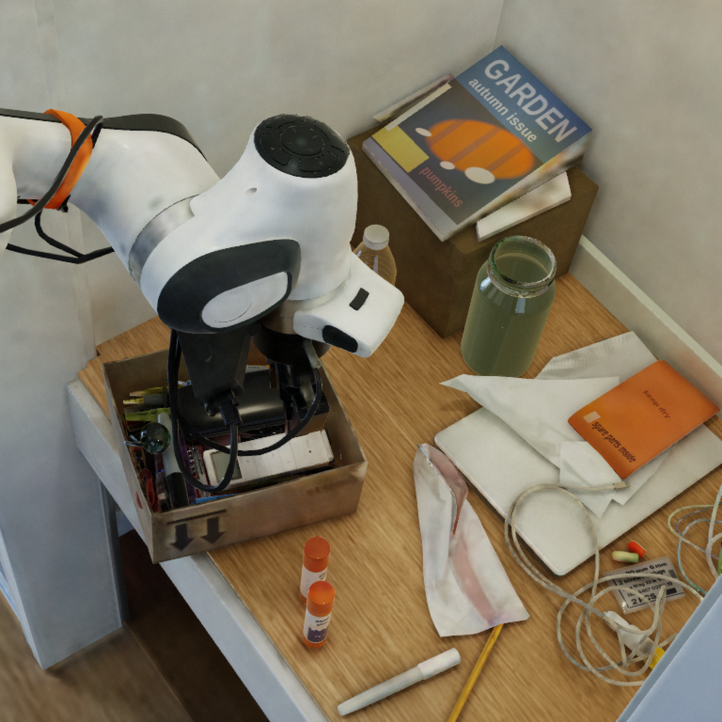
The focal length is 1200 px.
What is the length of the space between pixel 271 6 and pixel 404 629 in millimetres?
652

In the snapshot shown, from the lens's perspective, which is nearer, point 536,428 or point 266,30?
point 266,30

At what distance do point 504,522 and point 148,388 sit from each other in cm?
42.4

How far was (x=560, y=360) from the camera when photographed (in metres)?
1.46

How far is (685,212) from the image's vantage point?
136.0cm

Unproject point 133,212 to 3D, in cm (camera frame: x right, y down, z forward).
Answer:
(-16.2, -10.6, 85.6)

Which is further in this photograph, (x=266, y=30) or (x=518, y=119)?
(x=518, y=119)

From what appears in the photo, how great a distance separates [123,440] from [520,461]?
1.467 ft

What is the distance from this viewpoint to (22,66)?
40.55 inches

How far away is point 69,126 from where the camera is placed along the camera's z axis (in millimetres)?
834

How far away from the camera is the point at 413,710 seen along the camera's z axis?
3.930 ft

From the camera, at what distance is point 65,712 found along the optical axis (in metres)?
1.91

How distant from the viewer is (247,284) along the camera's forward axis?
0.85 metres

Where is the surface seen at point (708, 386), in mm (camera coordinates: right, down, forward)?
(417, 31, 1439)

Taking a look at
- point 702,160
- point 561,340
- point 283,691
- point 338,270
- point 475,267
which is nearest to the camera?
point 338,270

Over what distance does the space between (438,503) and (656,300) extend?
0.39m

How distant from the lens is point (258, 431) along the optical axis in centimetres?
131.4

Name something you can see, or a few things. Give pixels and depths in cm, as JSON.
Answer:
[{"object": "orange booklet", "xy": [667, 400], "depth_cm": 142.1}, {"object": "crumpled white sheet", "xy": [542, 422], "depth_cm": 138.9}, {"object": "green glass jar", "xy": [525, 284], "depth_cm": 131.4}, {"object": "tangled cables", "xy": [624, 663], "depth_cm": 117.8}, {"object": "crumpled white paper", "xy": [482, 601], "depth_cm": 126.8}]
